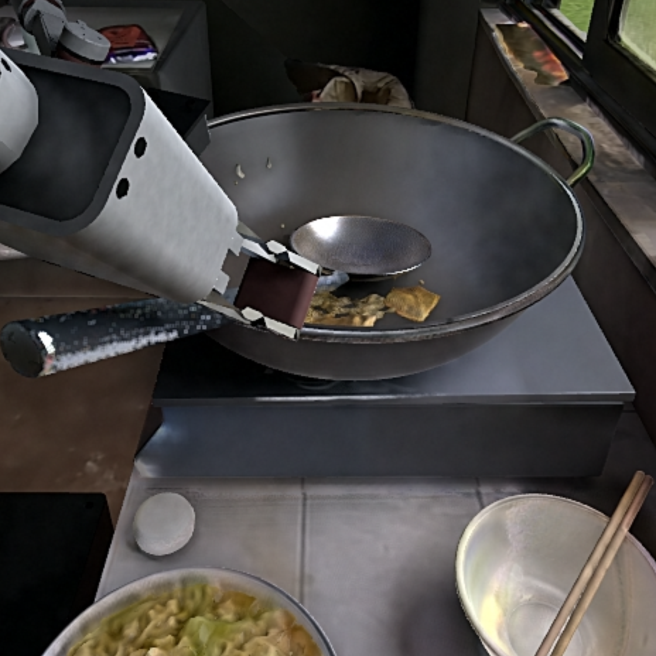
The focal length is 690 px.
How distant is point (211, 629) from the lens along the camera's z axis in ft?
1.441

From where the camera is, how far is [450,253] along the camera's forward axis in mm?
632

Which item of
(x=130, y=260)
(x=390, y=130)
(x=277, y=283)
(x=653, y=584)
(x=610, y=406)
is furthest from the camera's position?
(x=390, y=130)

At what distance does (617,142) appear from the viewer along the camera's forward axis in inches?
31.45

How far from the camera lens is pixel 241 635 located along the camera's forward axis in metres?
0.437

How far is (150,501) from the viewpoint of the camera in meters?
0.529

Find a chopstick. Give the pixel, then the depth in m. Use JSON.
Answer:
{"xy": [549, 641], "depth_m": 0.409}

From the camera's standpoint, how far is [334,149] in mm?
679

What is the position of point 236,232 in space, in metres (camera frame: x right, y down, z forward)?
(-0.033, -0.035, 0.246)

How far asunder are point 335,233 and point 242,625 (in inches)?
13.58

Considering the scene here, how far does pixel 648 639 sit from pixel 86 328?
380 millimetres

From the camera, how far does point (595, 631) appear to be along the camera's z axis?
18.45 inches

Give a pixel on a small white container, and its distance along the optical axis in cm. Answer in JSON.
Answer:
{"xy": [168, 532], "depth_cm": 51.0}

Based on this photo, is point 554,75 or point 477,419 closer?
point 477,419

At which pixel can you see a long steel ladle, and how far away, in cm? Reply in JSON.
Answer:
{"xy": [74, 330], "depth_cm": 22.6}

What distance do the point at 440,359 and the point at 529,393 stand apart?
0.094 metres

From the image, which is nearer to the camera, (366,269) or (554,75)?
(366,269)

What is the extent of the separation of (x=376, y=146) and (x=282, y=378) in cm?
28.1

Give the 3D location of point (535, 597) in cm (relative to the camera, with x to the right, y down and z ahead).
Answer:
(14.0, 17.9, 49.4)

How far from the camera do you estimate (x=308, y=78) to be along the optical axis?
146.6 cm
